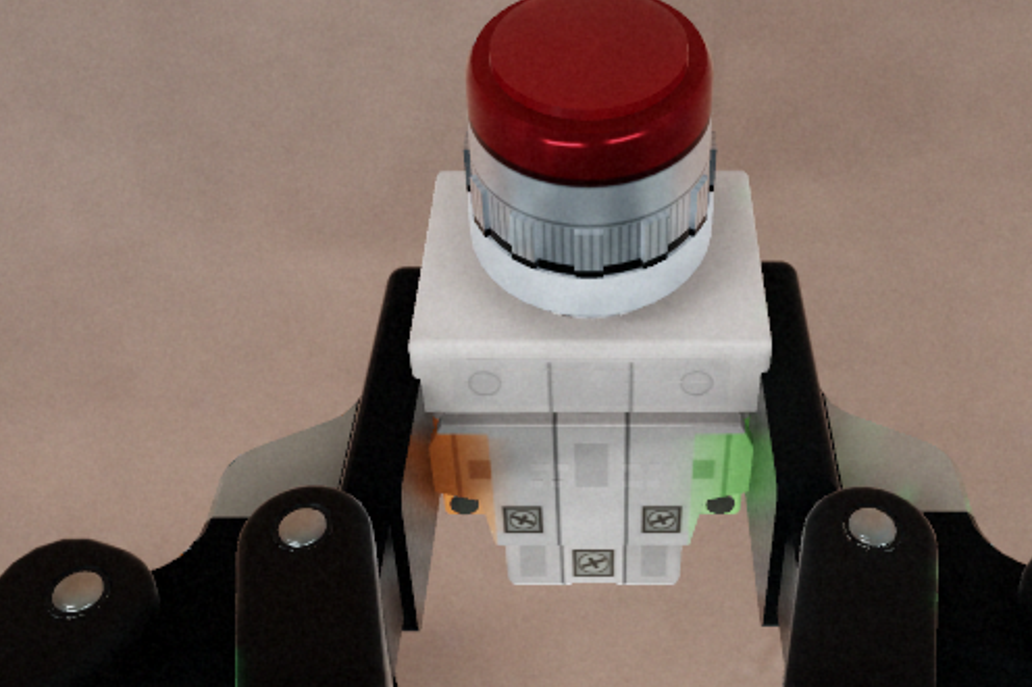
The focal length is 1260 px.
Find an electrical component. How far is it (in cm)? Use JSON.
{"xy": [650, 332], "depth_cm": 13.1}
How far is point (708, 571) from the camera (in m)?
0.262
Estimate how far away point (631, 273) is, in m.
0.125
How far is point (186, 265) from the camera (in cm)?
22.2
